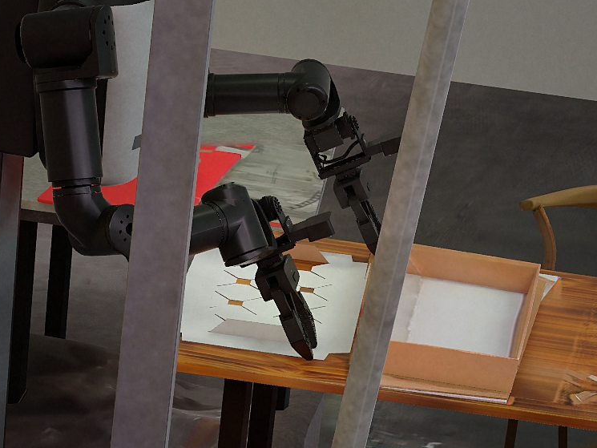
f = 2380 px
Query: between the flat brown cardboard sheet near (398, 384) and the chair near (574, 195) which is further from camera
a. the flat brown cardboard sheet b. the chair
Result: b
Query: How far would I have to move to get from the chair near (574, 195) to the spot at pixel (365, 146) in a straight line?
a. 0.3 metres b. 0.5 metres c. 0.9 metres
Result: c
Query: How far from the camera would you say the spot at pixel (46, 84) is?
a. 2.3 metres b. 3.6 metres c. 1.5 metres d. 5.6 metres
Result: b
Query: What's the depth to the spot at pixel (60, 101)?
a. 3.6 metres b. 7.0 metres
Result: a
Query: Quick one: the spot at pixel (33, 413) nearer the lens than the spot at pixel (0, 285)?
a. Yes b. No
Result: b
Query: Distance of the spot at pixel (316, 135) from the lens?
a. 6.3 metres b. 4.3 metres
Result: b
